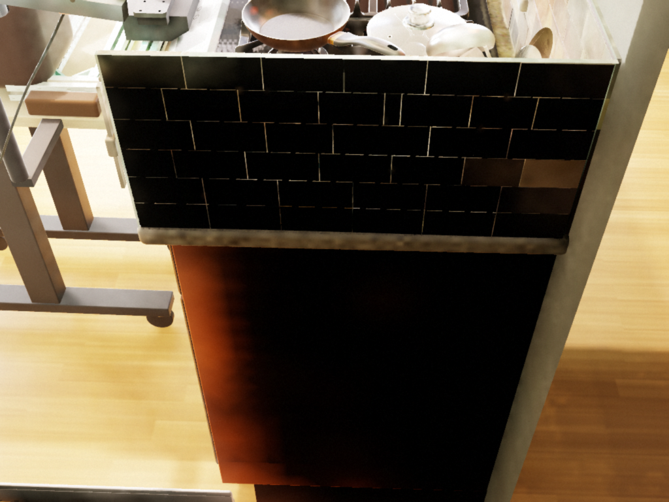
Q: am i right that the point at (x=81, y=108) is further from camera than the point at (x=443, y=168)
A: Yes
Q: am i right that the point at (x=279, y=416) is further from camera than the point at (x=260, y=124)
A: Yes
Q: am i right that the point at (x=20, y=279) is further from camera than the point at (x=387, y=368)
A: Yes
